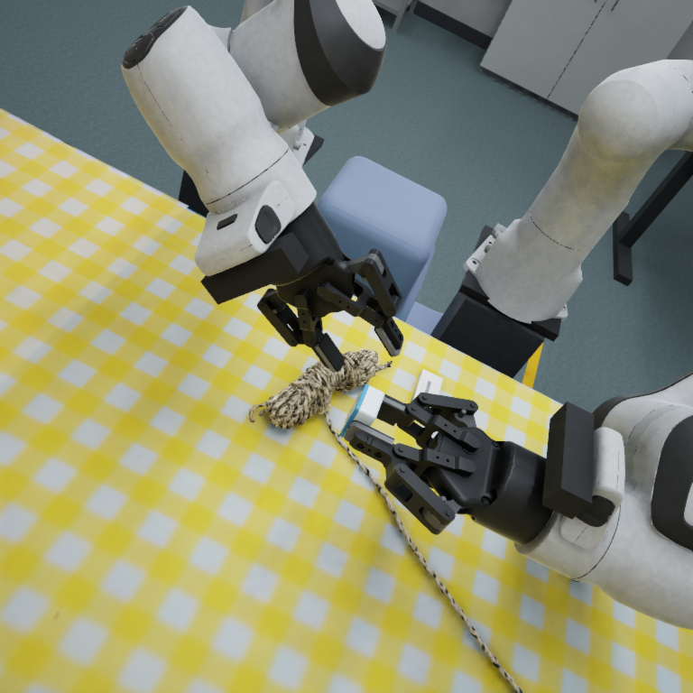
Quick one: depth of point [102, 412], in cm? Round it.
66 cm
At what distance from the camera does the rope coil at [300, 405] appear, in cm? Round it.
71 cm
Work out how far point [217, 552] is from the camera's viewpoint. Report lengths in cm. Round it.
60 cm
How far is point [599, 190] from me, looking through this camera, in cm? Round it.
84 cm
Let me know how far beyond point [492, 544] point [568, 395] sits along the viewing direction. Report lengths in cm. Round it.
141 cm
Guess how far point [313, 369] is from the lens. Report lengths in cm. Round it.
75 cm
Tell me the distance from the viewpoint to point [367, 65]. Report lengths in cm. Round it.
52 cm
